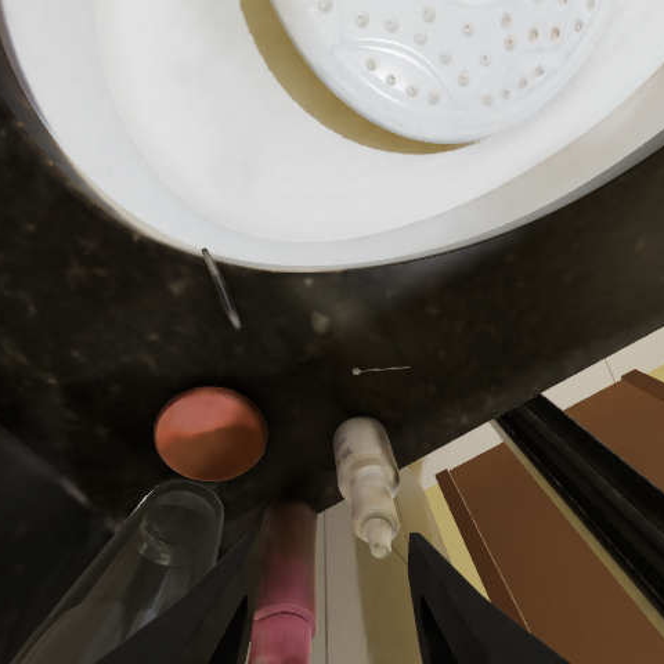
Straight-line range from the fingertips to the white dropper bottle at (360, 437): 2.8 inches.
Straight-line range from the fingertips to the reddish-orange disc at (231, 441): 3.6 inches.
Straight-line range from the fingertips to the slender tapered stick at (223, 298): 4.4 inches.
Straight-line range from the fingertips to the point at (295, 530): 3.6 inches.
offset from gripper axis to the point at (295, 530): Left: 0.8 inches, down: 2.1 inches.
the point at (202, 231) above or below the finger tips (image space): Above.
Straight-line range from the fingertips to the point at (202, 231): 6.9 inches.
